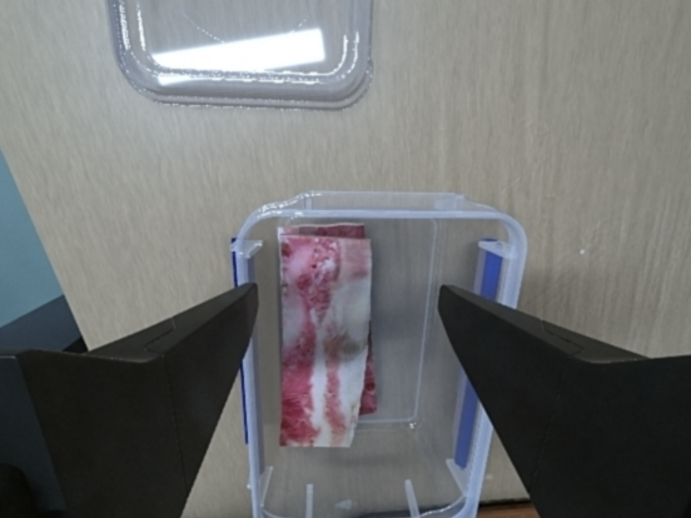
100 mm: is the bacon slice near [311, 279] wider than that?
Answer: Nope
From the camera, how far is the bacon slice near [311, 279]?
Answer: 178 mm.
